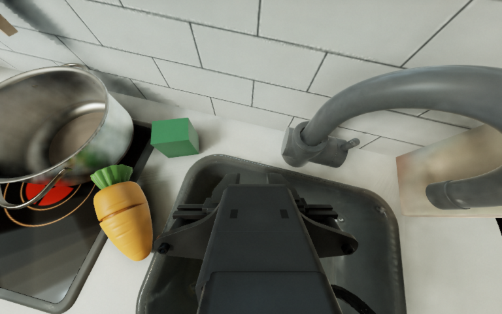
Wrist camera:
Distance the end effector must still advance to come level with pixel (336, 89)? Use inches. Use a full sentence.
For the fingertips to be even with pixel (336, 89), the arm must advance 0.9 in.
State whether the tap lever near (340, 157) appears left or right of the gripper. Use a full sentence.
To line up with the tap lever near (340, 157), the gripper must shift right.
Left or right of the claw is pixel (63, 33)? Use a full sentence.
In the photo, pixel (63, 33) is found to the left of the gripper.
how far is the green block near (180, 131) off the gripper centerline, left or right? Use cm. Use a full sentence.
Measured sideways from the fingers, the position of the green block near (180, 131) is 7.4 cm to the left.
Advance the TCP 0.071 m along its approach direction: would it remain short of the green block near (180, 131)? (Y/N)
N
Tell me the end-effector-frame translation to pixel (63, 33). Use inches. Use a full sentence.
Measured from the fingertips in gripper coordinates, pixel (63, 33) lies 7.0 in to the left, 5.0 in up and 2.2 in forward.
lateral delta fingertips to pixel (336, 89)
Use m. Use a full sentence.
Laterally, pixel (336, 89) lies away from the gripper tips by 0.069 m to the right.
